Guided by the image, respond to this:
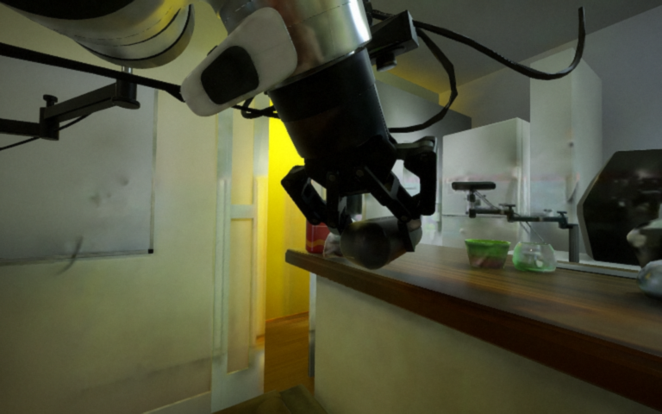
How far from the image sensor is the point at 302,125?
0.595 ft

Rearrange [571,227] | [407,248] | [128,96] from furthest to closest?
[571,227]
[128,96]
[407,248]

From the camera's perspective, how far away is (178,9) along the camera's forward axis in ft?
0.532

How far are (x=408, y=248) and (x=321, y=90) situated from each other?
0.163 m

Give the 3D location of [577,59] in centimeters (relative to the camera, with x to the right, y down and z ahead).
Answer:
(26.5, -15.9, 28.7)

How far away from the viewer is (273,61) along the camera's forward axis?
0.148m

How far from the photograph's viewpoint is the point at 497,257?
467 mm

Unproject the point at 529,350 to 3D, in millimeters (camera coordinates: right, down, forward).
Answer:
(180, 130, 242)

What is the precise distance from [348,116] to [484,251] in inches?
16.43

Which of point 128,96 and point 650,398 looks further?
point 128,96

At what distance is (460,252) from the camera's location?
2.226 feet

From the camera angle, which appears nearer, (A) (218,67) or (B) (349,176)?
(A) (218,67)

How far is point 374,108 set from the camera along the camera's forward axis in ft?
0.610

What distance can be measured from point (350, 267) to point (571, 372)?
11.94 inches

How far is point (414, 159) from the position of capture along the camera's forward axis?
7.65 inches

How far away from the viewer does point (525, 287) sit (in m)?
0.355

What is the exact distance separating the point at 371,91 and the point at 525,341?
0.260 metres
